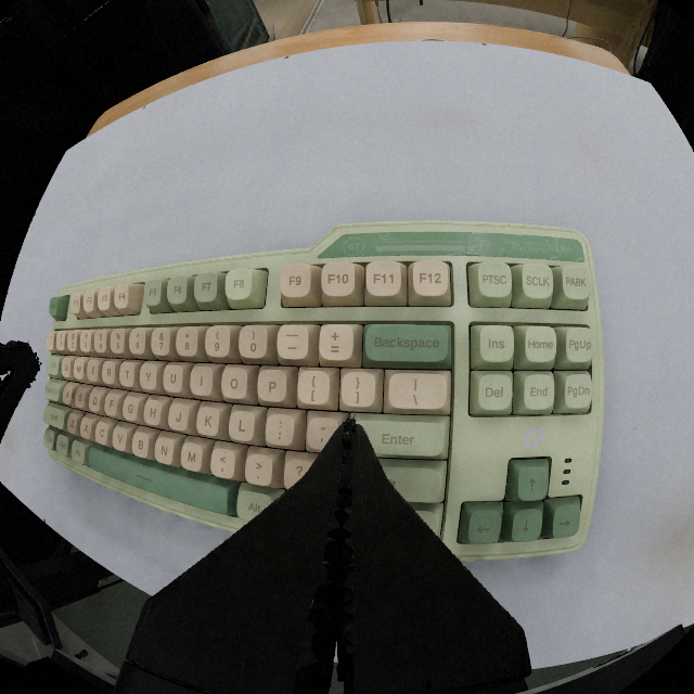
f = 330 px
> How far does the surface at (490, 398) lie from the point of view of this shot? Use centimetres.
Close to 12.1 cm.
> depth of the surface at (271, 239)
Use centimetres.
It's 19.3 cm away.
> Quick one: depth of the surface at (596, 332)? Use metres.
It's roughly 0.118 m from the lens.
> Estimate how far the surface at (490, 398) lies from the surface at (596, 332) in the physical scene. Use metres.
That's roughly 0.061 m.
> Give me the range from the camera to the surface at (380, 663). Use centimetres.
I'd estimate 2.2 cm.
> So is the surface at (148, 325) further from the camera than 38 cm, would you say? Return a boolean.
False
